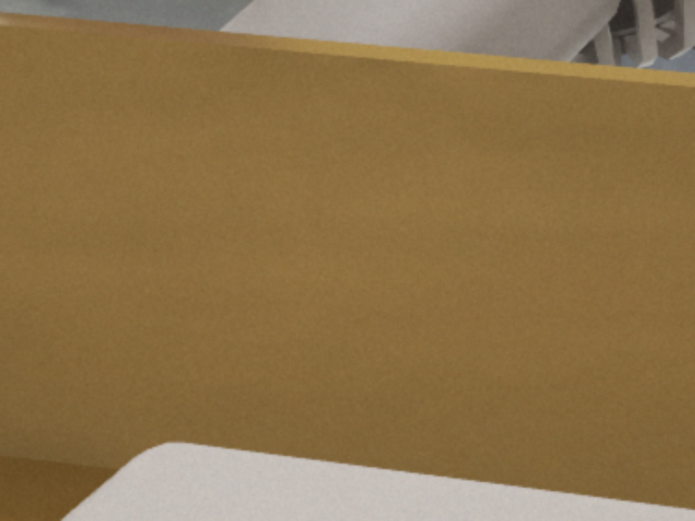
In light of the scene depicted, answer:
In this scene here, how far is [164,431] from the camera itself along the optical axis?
412 mm

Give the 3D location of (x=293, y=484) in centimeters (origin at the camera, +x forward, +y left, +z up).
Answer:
(35.3, 0.5, -2.2)

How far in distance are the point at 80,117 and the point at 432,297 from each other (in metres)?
0.042

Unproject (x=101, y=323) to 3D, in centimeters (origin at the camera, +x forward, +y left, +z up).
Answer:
(40.5, 2.7, -0.7)

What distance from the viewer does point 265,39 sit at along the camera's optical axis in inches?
15.05

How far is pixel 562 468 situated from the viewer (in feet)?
1.318

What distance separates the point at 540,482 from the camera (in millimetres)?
403

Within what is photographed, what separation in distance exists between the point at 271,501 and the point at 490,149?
0.051 m

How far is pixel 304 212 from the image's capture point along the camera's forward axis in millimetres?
391

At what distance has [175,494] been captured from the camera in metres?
0.353

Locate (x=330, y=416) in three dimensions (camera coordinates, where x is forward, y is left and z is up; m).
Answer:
(0.405, 0.002, -0.017)

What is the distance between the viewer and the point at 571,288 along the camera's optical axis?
0.388 meters

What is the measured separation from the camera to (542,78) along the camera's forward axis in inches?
14.74

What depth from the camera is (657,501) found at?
1.316 ft
